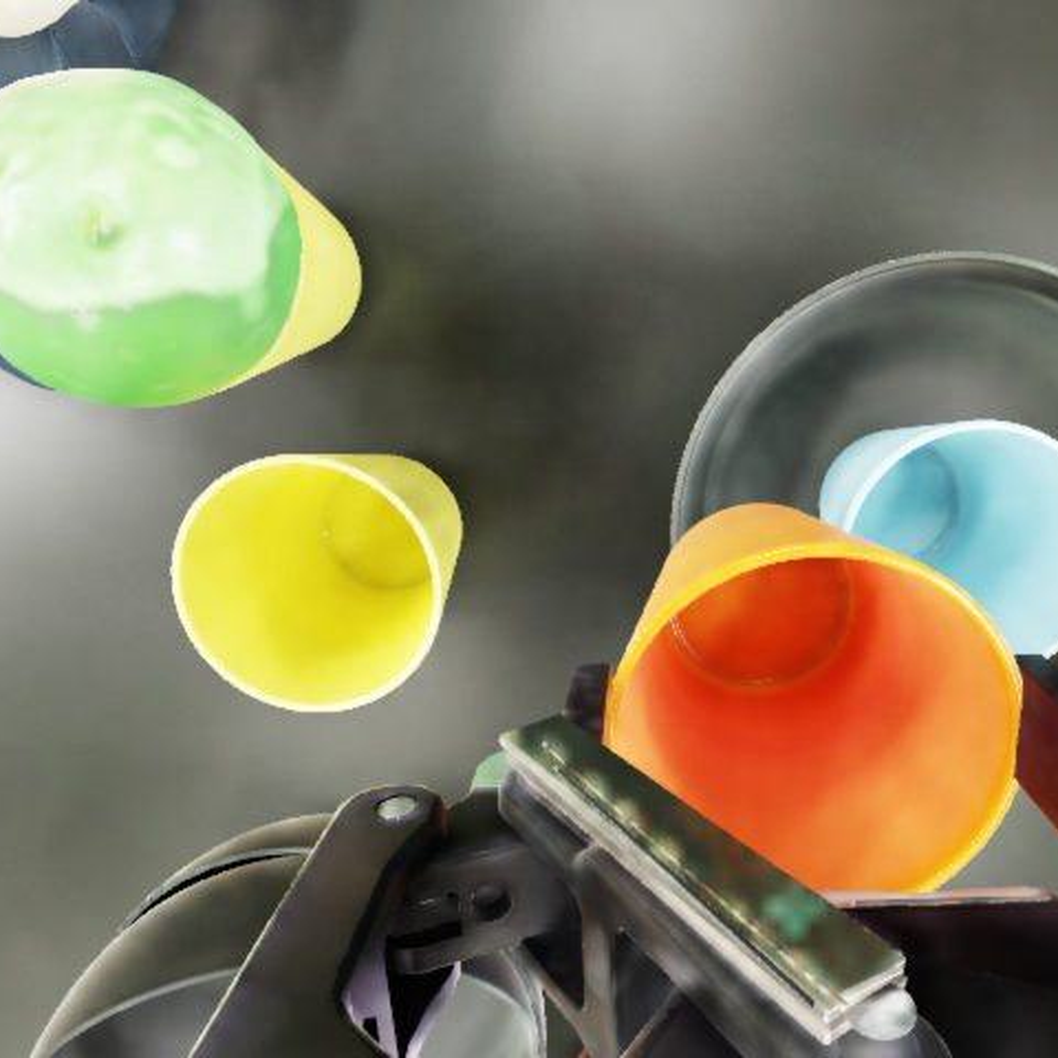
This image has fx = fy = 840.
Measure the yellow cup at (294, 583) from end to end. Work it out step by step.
Actual size ≈ 8.0 cm
Edges: (171, 583), (449, 583)
Size in the image = 449 − 171 = 278 px
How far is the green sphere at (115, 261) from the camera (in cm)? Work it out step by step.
Actual size ≈ 7.6 cm
Edges: (115, 68), (115, 405)
Size in the image = 405 − 68 = 337 px
Depth = focal length × actual size ÷ size in the image = 840 × 7.6 ÷ 337 = 18.9 cm
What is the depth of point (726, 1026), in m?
0.07
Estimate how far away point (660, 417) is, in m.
0.32
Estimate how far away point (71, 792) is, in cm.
34.9
